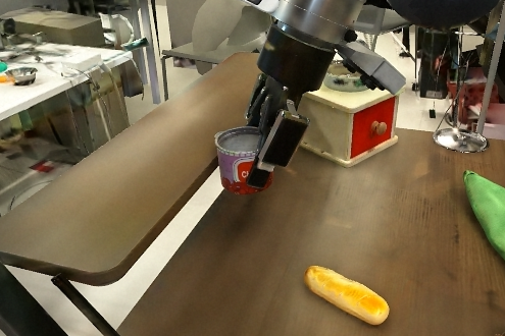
Length of the yellow bread roll near (375, 309) (longest side) (cm)? Tell me briefly.
Answer: Around 9.9cm, longest side.
Before I do anything, I need to know how wide the yellow bread roll near (375, 309) is. (Unit: cm) Tell me briefly.
Answer: I'd say 3.2cm.
What is the Euclidean distance between the metal pot lid near (462, 141) and the yellow bread roll near (375, 309) (cm)? Tell me briefly.
Answer: About 47.3cm.
